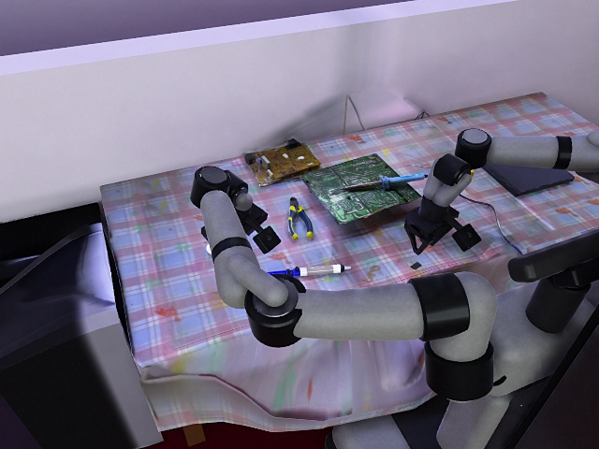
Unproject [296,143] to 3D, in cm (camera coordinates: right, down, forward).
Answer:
(-1.0, -24.5, 151.0)

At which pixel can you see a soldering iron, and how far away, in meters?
(415, 178), 1.319 meters

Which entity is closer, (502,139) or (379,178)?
(502,139)

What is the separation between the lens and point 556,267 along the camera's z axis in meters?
0.647

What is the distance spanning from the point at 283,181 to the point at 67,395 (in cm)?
75.0

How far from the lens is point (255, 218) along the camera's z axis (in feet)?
3.383

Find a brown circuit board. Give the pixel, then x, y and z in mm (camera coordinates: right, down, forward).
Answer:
[295, 157], at (-12, -198, 1477)

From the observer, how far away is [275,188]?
1.403 meters

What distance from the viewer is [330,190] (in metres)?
1.323

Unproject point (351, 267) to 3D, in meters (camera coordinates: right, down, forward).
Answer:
(0.123, 0.101, 1.179)

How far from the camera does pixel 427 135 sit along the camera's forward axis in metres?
1.615

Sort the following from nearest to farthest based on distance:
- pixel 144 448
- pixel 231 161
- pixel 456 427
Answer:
pixel 456 427
pixel 144 448
pixel 231 161

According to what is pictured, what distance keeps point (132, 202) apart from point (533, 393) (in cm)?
104.7

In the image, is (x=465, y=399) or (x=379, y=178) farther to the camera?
(x=379, y=178)

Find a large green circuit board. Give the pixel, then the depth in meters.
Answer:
(357, 200), 1.294 meters

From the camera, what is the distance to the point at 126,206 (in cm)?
133.6

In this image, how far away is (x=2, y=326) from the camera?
1.060 meters

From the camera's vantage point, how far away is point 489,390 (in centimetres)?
70.5

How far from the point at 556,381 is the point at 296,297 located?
0.389 metres

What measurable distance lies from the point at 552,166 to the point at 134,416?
3.524ft
